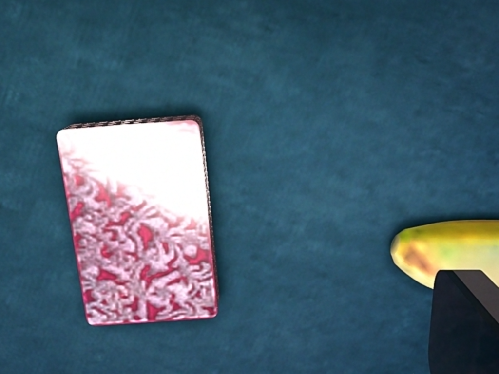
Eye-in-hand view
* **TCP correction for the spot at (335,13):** right: 4.2 centimeters / up: 5.9 centimeters
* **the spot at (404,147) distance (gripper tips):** 16.6 centimeters
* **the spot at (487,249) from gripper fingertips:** 17.0 centimeters
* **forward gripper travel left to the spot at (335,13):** 14.8 centimeters
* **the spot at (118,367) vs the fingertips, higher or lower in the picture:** lower
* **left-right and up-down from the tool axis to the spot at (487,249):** right: 10.6 centimeters / down: 3.7 centimeters
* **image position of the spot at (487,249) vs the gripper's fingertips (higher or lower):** higher
